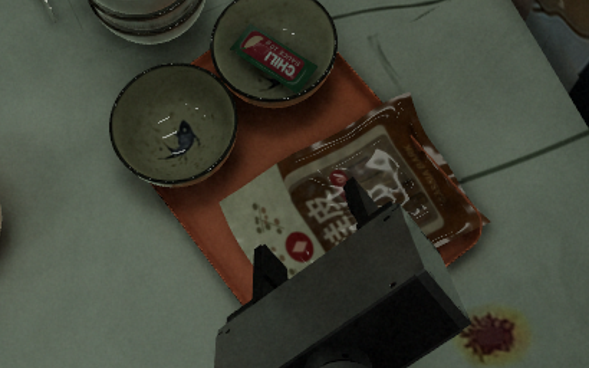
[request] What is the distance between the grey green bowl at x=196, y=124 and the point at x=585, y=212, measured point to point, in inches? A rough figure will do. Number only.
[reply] 14
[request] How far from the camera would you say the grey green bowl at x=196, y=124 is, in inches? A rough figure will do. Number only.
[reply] 31
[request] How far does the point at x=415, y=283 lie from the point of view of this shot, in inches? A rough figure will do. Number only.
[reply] 17
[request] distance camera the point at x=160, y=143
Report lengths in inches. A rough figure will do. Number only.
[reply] 30
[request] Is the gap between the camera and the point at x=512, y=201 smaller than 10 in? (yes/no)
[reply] No.
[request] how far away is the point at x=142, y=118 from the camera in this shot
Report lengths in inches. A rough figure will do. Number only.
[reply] 30
